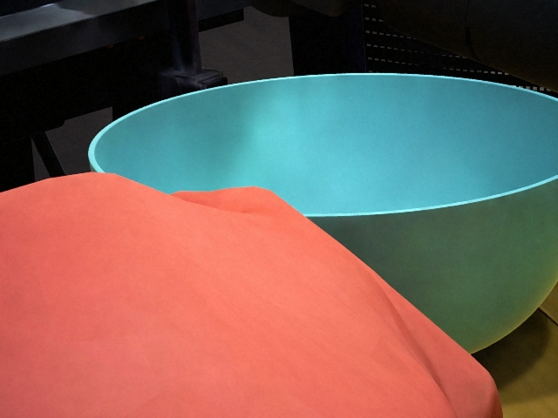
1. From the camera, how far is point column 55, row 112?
103.6 centimeters
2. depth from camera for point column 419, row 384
46.1 centimeters
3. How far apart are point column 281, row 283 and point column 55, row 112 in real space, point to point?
59.4 centimeters
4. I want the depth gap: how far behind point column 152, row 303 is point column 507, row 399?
18.8 centimeters
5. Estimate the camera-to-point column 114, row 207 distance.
43.6 centimeters
